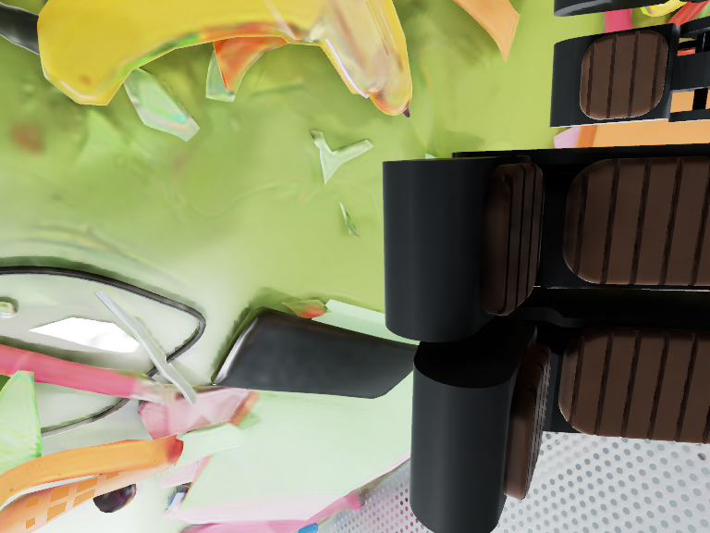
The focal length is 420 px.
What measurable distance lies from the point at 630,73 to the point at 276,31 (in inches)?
4.40

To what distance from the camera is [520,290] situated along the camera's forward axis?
52 mm

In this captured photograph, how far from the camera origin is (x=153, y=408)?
1.031ft

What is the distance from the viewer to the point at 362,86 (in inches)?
6.85

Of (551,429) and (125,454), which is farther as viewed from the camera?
(125,454)

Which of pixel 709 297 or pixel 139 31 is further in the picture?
pixel 139 31

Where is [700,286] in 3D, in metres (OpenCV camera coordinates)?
(0.050, 0.003, 0.061)

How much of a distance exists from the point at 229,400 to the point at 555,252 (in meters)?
0.327

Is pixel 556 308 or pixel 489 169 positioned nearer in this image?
pixel 489 169

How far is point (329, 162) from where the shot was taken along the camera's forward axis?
0.708 feet

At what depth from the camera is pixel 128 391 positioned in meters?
0.283

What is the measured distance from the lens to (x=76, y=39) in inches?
5.16

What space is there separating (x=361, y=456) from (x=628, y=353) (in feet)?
1.458

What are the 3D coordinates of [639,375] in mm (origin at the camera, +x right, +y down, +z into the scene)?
(42, 16, 62)

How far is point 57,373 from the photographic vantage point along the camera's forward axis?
0.255 metres

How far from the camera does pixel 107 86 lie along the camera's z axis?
14.4 cm

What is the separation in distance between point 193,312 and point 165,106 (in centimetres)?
12.7
